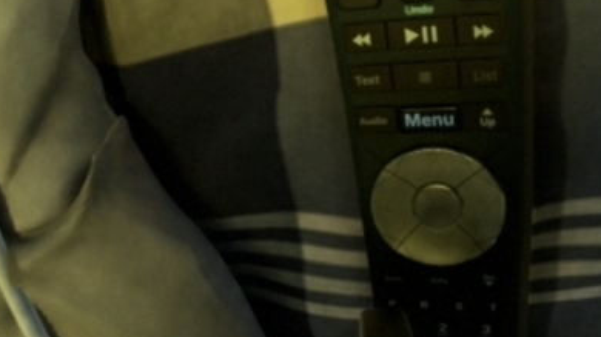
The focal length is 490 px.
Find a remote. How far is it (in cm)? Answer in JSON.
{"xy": [456, 262], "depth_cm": 12.2}
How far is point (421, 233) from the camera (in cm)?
12.4
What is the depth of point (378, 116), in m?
0.113
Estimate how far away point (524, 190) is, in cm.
11.6
